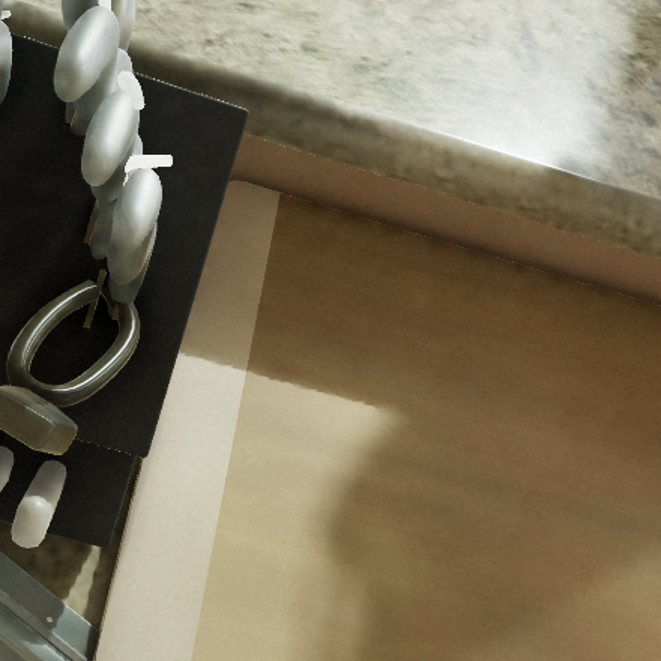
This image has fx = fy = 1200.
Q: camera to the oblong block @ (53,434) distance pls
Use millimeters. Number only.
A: 316
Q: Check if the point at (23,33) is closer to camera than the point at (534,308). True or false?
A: true
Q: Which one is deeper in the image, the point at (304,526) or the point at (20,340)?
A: point at (304,526)
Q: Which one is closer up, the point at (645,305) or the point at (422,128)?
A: point at (422,128)
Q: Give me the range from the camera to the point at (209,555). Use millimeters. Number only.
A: 525
